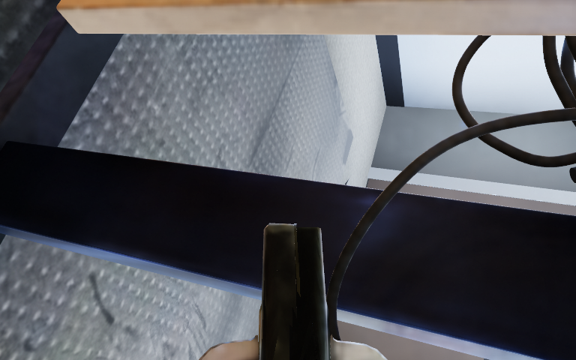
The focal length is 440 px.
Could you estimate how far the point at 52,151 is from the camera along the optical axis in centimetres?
41.1

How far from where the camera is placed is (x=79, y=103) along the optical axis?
1.690 ft

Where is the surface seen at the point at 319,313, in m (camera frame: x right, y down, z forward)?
(0.006, 0.025, 0.082)

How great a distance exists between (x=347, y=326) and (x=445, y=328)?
71.34 inches

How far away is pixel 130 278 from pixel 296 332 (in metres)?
0.731

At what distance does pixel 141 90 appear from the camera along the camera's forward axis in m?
0.711

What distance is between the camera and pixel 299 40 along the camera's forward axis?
1258 mm

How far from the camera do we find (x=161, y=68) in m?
0.748

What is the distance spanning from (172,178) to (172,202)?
22mm

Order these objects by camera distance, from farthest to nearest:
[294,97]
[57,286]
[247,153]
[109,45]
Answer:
[294,97]
[247,153]
[57,286]
[109,45]

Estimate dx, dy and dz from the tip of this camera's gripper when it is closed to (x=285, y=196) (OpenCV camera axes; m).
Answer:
(-0.003, -0.005, 0.207)

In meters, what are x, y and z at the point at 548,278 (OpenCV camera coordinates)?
(0.140, 0.053, 0.238)

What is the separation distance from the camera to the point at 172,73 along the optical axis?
77.6 cm

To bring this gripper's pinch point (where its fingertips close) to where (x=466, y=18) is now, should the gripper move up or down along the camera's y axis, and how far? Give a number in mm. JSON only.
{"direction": "up", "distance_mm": 56}

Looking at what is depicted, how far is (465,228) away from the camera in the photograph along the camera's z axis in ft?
0.867

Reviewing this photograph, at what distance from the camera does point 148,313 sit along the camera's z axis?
2.633ft

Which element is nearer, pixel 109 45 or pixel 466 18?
pixel 466 18

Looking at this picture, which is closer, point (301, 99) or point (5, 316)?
point (5, 316)

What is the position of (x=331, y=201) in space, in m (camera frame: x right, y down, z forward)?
(0.030, 0.014, 0.299)

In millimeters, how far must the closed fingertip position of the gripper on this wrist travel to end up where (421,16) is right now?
68

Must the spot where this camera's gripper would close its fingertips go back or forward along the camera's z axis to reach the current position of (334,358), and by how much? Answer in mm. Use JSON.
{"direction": "back", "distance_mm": 26}

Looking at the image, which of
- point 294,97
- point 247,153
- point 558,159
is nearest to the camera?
point 558,159

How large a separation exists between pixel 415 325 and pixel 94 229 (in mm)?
250

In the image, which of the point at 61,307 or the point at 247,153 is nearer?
the point at 61,307

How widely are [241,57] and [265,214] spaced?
74.0cm

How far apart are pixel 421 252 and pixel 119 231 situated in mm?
223

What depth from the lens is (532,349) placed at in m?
0.225
